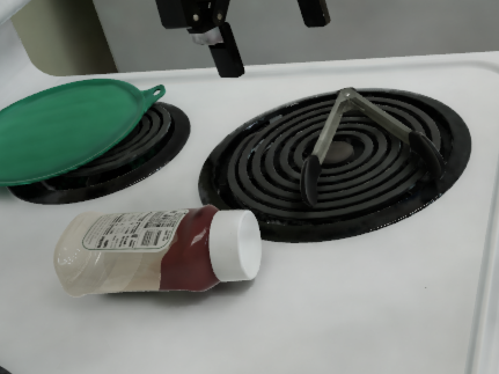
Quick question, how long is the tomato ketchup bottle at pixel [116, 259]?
Approximately 4.7 inches
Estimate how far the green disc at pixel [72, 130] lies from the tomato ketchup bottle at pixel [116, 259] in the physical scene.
Approximately 11.4 inches
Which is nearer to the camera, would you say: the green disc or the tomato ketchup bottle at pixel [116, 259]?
The tomato ketchup bottle
